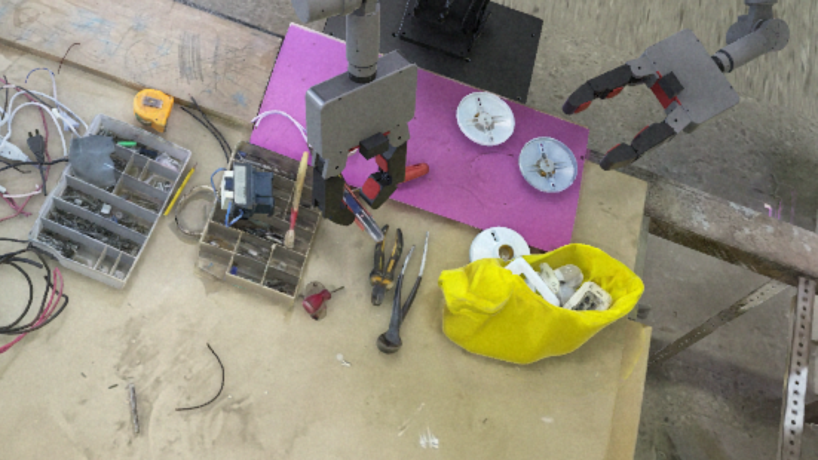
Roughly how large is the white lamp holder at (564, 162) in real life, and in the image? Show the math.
True span ≈ 11.4 cm
Edges: (519, 164), (577, 164)
Span in pixels = 577 - 519 = 58 px
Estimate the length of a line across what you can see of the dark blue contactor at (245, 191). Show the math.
True span ≈ 9.4 cm
Edges: (237, 161), (252, 215)
Span in pixels = √((252 - 237)² + (215 - 161)²) = 56 px
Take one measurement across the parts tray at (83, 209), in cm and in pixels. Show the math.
True span ≈ 17.6 cm
Edges: (61, 175), (155, 223)
Span in pixels = √((155 - 61)² + (223 - 175)²) = 106 px
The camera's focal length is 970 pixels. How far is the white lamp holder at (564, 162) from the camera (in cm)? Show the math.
Distance = focal length · true span / span in pixels = 970 · 11.4 / 58 = 190.7 cm
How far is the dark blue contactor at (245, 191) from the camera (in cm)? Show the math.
Distance = focal length · true span / span in pixels = 970 · 9.4 / 56 = 162.8 cm
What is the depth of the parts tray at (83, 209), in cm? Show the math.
Distance = focal length · true span / span in pixels = 970 · 17.6 / 106 = 161.1 cm
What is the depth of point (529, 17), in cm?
244.3
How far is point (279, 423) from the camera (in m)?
1.598
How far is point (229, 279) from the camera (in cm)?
164.8
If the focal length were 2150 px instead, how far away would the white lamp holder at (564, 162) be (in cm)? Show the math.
Distance = focal length · true span / span in pixels = 2150 · 11.4 / 58 = 422.6 cm
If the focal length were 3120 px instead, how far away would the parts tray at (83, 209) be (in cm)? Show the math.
Distance = focal length · true span / span in pixels = 3120 · 17.6 / 106 = 518.0 cm
